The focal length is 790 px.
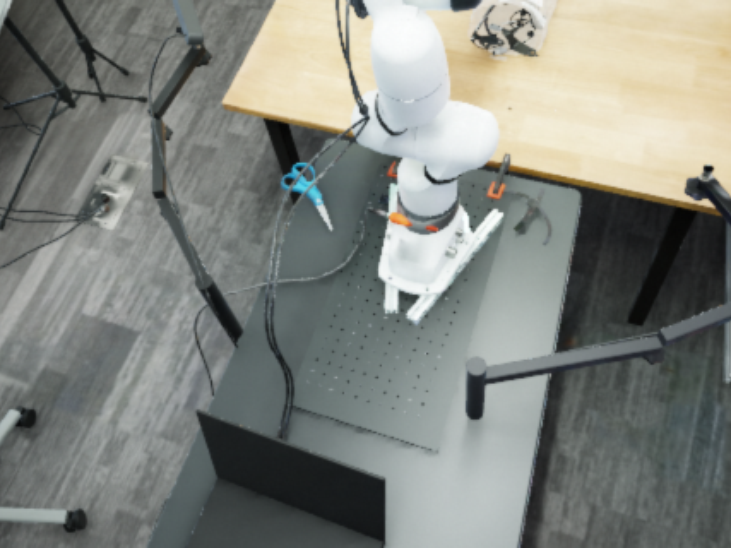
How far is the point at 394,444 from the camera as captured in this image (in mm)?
1501

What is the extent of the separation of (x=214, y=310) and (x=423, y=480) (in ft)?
1.635

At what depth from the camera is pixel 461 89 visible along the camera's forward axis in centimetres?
188.4

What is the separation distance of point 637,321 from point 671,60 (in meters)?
0.779

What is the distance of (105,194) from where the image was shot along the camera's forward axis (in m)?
2.738

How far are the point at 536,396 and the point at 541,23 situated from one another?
0.899 metres

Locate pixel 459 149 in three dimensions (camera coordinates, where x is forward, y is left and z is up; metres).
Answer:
(1.308, -0.155, 0.204)

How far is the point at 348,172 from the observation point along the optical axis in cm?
181.1

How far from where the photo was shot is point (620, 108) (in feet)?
5.929

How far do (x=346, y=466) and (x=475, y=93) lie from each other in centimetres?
100.5

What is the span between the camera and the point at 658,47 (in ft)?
6.160

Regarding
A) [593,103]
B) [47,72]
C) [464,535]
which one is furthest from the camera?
[47,72]

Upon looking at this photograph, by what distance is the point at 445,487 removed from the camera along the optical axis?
145.3 centimetres

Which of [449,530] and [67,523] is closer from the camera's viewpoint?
[449,530]

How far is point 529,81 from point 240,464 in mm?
1105

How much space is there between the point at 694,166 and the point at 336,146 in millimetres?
786

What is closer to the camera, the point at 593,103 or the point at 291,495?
the point at 291,495

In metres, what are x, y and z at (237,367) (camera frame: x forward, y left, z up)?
(1.613, 0.263, -0.191)

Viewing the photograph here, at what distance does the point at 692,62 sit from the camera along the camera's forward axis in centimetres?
184.5

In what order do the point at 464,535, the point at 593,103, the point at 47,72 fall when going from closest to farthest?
the point at 464,535
the point at 593,103
the point at 47,72

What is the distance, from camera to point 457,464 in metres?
1.470

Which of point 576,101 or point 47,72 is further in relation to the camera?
point 47,72

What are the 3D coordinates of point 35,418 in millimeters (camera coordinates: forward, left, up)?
(2389, 1011, -443)
